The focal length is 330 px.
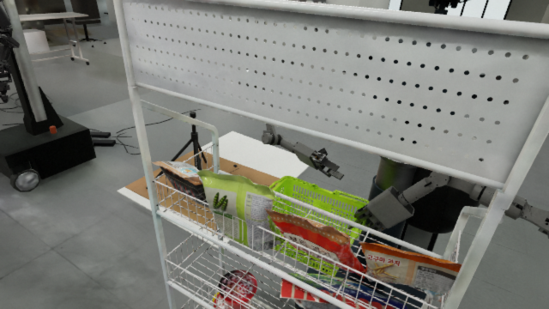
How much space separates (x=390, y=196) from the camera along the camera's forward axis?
949 mm

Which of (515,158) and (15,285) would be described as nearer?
(515,158)

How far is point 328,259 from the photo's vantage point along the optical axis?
0.61 meters

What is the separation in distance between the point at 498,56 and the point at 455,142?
110mm

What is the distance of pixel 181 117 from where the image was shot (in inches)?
32.88

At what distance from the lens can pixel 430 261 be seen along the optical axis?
52.2 cm

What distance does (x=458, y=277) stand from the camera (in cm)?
48.2

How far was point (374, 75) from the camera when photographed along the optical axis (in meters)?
0.43

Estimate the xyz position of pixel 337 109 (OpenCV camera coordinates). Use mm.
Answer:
(93, -66, 480)

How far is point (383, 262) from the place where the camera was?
557mm

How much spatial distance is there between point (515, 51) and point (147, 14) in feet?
1.84

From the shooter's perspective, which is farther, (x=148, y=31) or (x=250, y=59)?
(x=148, y=31)

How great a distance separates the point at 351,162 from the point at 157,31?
2.57m

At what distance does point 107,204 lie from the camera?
7.490 feet

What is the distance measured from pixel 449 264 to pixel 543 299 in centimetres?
183.4

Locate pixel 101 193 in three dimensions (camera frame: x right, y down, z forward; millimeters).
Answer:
(-1270, 287, 2391)

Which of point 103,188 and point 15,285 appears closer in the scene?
point 15,285
